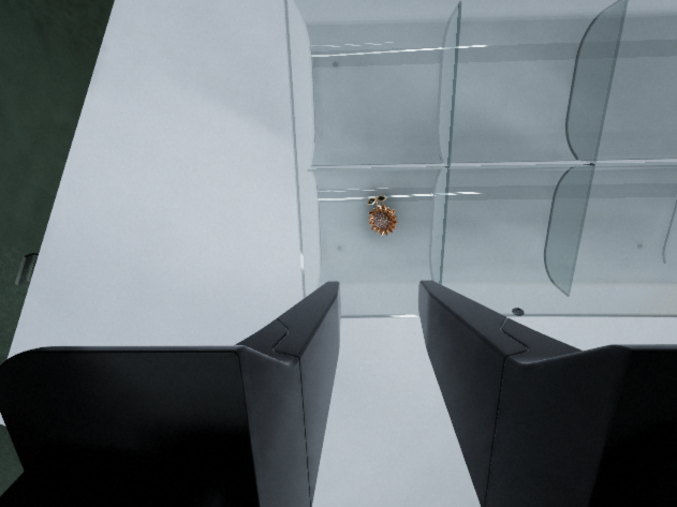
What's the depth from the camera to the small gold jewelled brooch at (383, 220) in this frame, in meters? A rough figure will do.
Close to 0.16 m.
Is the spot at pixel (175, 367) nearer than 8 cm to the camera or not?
Yes.
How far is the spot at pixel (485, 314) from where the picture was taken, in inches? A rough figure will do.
3 in from the camera.
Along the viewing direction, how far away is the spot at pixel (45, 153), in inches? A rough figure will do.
That's 32 in.
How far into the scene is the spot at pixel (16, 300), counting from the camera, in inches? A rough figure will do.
I'd say 37 in.
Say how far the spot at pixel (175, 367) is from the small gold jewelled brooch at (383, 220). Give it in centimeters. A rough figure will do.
Looks like 13 cm.
